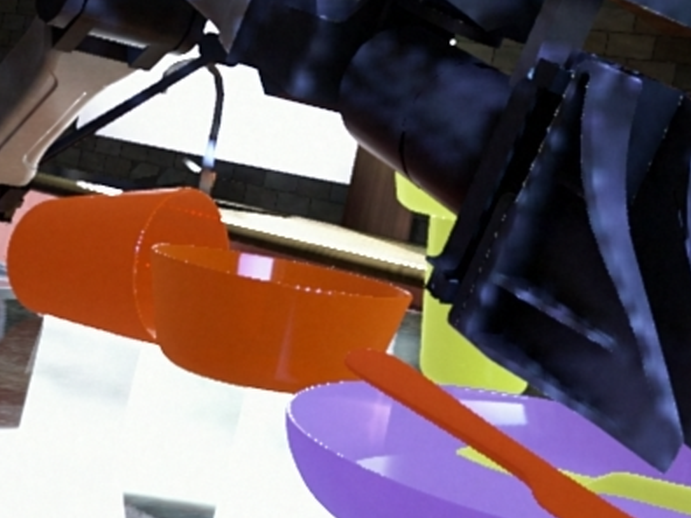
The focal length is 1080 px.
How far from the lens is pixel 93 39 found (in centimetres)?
71.3

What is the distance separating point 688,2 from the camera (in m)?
0.385

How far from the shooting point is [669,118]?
14.40 inches

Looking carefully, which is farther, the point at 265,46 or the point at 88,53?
the point at 88,53

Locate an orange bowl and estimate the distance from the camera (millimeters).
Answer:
[308, 317], 449 millimeters

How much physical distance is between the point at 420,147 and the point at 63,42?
0.363 m

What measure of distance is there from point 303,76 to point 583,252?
162mm

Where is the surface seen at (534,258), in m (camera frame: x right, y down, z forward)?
(0.062, 0.000, 0.354)

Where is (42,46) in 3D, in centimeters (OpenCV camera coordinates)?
(-19.2, -13.6, 70.8)

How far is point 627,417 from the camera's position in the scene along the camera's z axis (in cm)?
32.3

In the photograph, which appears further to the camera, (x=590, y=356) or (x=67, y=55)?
(x=67, y=55)

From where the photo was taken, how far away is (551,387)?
337 mm

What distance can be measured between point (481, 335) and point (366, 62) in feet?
0.443

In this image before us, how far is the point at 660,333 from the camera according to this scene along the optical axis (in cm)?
35.7

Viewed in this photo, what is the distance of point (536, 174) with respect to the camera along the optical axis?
336mm

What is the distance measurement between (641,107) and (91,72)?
46.3 cm

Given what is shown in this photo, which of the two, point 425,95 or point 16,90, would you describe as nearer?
point 425,95

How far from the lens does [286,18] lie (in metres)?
0.467
